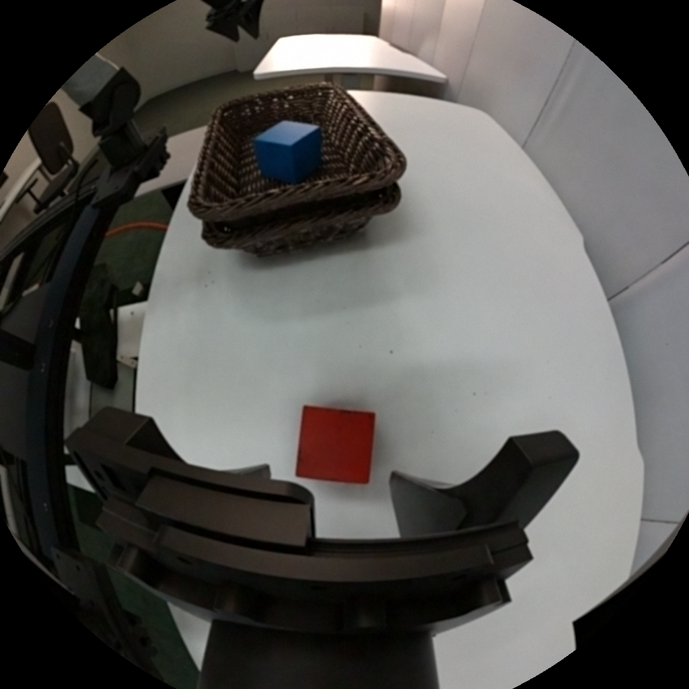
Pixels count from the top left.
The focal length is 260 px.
lateral delta fingertips to the dark brown wicker basket at <341, 219>
Give it in millimeters.
right by 6 mm
lateral delta fingertips to the red cube at <343, 433>
Give it in millimeters.
right by 8 mm
lateral delta fingertips to the blue cube at <287, 154>
Give it in millimeters.
left by 46 mm
lateral delta fingertips to the surface at <200, 186>
Give it in millimeters.
left by 118 mm
lateral delta fingertips to the surface at <313, 192>
Give it in millimeters.
left by 15 mm
lateral delta fingertips to the surface at <247, 177>
Give it in millimeters.
left by 108 mm
Estimate how much forward motion is left before the fingertips draw even with the red cube at <343, 433>. Give it in millimeters.
around 27 mm
Looking down the gripper's axis, how far ahead of the tips is the blue cube at <287, 154> in millimeters?
around 150 mm
